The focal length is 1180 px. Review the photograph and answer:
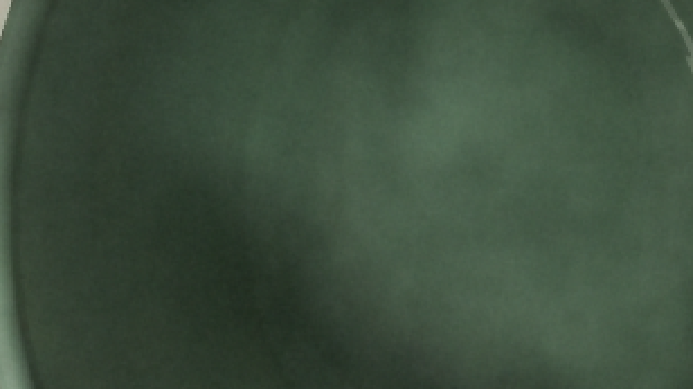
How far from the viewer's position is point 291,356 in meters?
0.212

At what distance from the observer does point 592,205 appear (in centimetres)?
23.0

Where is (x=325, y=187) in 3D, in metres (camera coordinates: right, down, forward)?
(-0.004, -0.001, 0.221)

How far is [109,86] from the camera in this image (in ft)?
0.544

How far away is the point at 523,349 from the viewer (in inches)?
9.06

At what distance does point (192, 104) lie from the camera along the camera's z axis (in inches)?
7.60

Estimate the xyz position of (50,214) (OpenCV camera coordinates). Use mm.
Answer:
(-37, 3, 154)

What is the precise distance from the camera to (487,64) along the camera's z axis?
0.223 metres

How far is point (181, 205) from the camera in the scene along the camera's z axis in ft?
0.638

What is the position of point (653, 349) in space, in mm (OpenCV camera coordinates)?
(60, 31, 228)

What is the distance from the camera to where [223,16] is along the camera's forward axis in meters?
0.192

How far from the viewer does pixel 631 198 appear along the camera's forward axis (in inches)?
9.07
